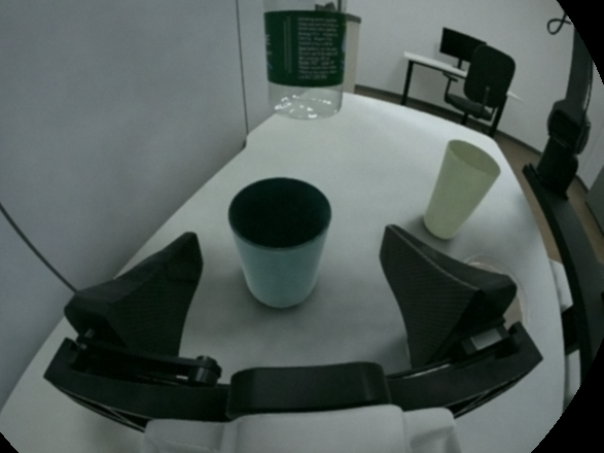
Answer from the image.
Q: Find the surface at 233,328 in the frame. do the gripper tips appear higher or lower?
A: The gripper tips are higher in the frame.
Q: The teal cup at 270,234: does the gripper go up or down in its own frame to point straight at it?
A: In the end effector's frame, the vertical direction toward the teal cup at 270,234 is down.
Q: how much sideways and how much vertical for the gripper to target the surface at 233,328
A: The alignment correction needed for the surface at 233,328 in the gripper frame is 47mm to the left and 118mm down.
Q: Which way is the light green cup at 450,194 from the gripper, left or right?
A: To bring the tool in line with the light green cup at 450,194, nudge it right.
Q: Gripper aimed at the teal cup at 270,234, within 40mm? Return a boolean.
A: False
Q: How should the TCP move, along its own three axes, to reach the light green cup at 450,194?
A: In the end effector's frame, the offset from the fingertips to the light green cup at 450,194 is 185mm to the right, 14mm down and 110mm forward.
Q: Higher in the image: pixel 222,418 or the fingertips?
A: In the image, the fingertips appear higher than pixel 222,418.
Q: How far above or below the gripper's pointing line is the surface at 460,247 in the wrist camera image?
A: From the hand camera's perspective, the surface at 460,247 is offset from the gripper centerline by 87mm down.
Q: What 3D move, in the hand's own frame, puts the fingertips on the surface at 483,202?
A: In the end effector's own frame, reaching the surface at 483,202 takes a move of 346mm to the right, 58mm down and 191mm forward.
